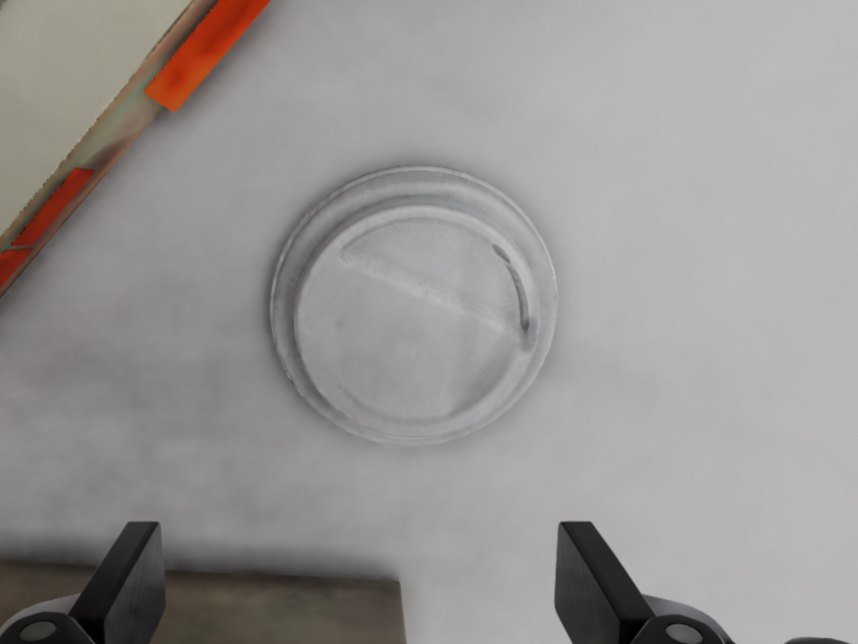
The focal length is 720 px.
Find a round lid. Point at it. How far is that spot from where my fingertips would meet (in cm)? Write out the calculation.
Where the fingertips would meet: at (359, 536), depth ≈ 17.0 cm
Round lid: at (447, 266), depth ≈ 21.4 cm
Forward = object depth − fingertip depth = 21.4 − 17.0 = 4.4 cm
Right of the fingertips ≈ 2.6 cm
Down from the fingertips ≈ -6.9 cm
Straight-line distance = √(forward² + right² + down²) = √(4.4² + 2.6² + (-6.9)²) = 8.6 cm
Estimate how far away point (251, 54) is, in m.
0.211
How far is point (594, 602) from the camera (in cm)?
13.1
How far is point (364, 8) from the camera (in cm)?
20.7
